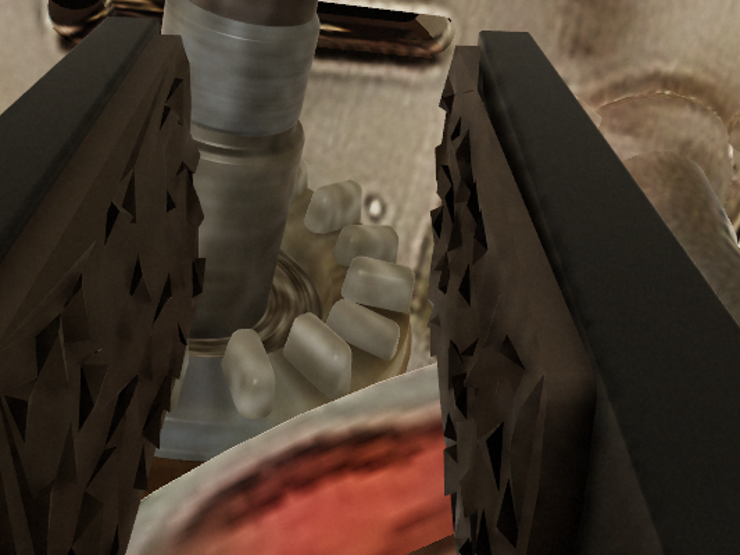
**depth of the spot at pixel [674, 132]**
Around 315 millimetres.

**which is nearer, the spot at pixel [719, 10] or the spot at pixel [331, 545]**
The spot at pixel [331, 545].

**What distance is the spot at pixel [407, 323] from the camera at?**
Around 219 millimetres.

**Depth to the spot at pixel [282, 464], please.**
Around 107 millimetres.

**Tell me: the spot at pixel [110, 500] or the spot at pixel [656, 17], which is nearer the camera?**
The spot at pixel [110, 500].

**What is the true 3D distance from the spot at pixel [674, 132] to the spot at pixel [656, 17]?**
Around 42 millimetres.

**What is the distance between the spot at pixel [282, 464] and the spot at pixel [407, 323], measured point to point?**
Around 113 millimetres.

